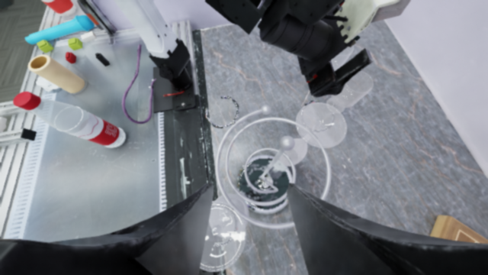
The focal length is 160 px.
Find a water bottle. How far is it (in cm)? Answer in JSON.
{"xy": [116, 136], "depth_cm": 44.0}
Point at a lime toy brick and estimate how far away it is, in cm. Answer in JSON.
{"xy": [47, 46], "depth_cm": 59.9}
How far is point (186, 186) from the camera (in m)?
0.43
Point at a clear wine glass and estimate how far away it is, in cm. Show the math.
Pixel: (329, 131)
Edges: (301, 107), (320, 148)
Apparent size = sqrt((320 - 301)^2 + (148 - 107)^2) = 45 px
Physical size ≈ 6.2 cm
Depth = focal length * physical size / apparent size = 160 * 6.2 / 45 = 22.0 cm
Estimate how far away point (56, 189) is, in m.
0.44
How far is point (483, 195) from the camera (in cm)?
40.7
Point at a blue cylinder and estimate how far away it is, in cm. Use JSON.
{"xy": [33, 39], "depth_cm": 60.1}
